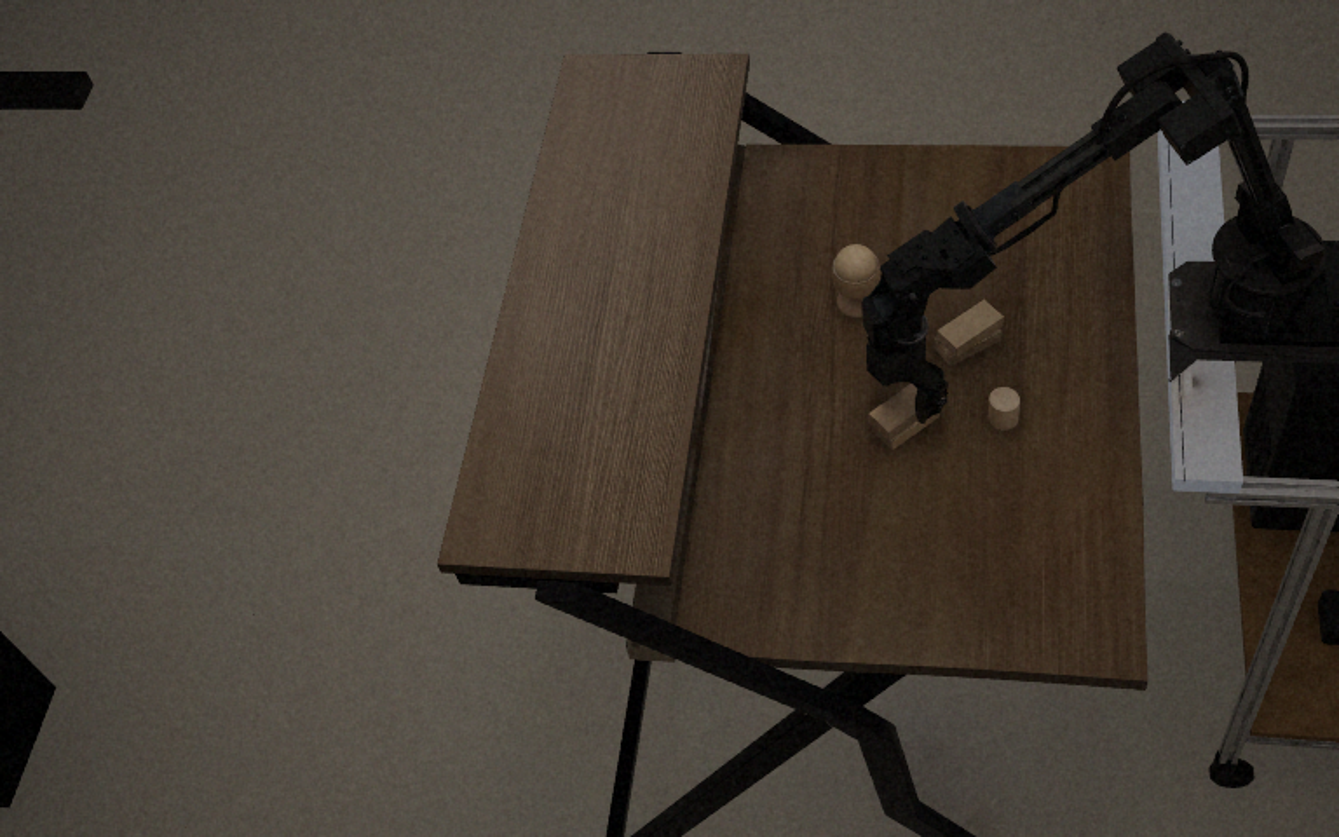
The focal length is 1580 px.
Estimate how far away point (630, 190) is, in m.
1.569
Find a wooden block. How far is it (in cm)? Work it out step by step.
Position in the image: (961, 332)
Endpoints: (945, 345), (997, 310)
Apparent size = √((997 − 945)² + (345 − 310)²) = 63 px
Physical size ≈ 6.3 cm
Depth = focal length × physical size / apparent size = 1580 × 6.3 / 63 = 158.0 cm
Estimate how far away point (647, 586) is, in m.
1.458
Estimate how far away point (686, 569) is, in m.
1.464
